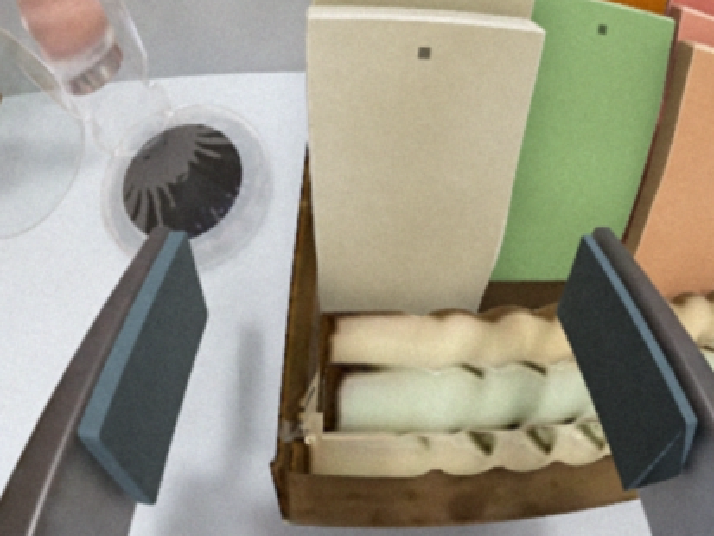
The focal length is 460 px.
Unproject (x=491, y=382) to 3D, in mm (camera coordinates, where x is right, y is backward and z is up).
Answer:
(36, -118, -31)

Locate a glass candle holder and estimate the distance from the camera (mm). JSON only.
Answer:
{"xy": [210, 201], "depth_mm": 165}

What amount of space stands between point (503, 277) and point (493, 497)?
69mm

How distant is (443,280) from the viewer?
0.433ft

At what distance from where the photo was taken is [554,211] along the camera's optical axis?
0.428ft

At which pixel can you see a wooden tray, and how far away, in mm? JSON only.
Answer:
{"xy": [438, 500], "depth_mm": 119}

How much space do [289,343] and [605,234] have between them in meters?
0.085

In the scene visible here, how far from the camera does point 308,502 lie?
0.389 feet

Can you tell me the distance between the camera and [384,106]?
0.312 ft

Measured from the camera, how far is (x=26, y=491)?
0.126 feet

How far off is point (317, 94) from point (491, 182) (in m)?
0.047

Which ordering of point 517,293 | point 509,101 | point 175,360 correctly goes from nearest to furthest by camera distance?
point 175,360 < point 509,101 < point 517,293

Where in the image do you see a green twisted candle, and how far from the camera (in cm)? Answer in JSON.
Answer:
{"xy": [419, 400], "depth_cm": 11.5}

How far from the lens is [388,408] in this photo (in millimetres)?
113

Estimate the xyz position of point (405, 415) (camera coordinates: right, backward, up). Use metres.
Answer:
(0.012, -0.113, -0.038)

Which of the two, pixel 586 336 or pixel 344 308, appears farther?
pixel 344 308

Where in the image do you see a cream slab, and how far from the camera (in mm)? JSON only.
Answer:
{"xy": [412, 191], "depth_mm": 110}

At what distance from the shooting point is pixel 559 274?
14.5 cm

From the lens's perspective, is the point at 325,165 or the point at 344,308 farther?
the point at 344,308

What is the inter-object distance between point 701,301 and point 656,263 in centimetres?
2.4

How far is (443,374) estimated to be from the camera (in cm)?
11.9
